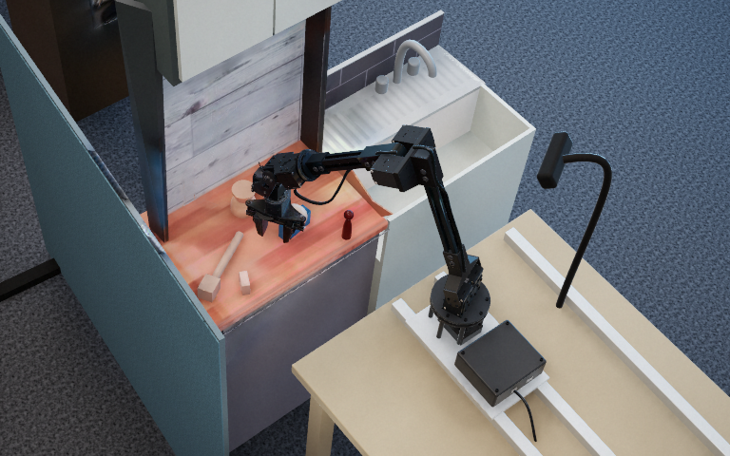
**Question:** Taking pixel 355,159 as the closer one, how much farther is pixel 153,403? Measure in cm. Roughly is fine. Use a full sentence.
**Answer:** The offset in depth of pixel 153,403 relative to pixel 355,159 is 62 cm.

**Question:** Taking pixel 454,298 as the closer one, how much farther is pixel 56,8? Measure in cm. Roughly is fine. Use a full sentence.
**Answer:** The offset in depth of pixel 56,8 relative to pixel 454,298 is 77 cm.

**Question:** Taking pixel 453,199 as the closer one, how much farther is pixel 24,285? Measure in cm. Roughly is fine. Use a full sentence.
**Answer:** The offset in depth of pixel 24,285 relative to pixel 453,199 is 34 cm.

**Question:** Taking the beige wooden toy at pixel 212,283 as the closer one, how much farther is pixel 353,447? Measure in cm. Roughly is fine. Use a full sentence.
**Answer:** The offset in depth of pixel 353,447 relative to the beige wooden toy at pixel 212,283 is 46 cm.

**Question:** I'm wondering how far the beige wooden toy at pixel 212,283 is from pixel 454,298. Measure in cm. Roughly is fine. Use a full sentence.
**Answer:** The distance from pixel 454,298 to the beige wooden toy at pixel 212,283 is 41 cm.

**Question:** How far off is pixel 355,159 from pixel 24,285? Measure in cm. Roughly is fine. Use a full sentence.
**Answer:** The straight-line distance between pixel 24,285 and pixel 355,159 is 112 cm.

